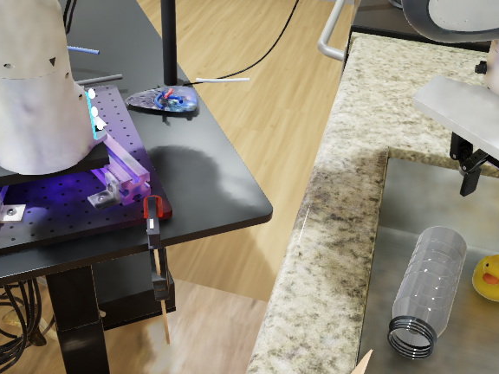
- Before the grasp: does the clear bottle at 421,298 fit within a 100 mm grip aperture?
a: Yes
b: No
- a
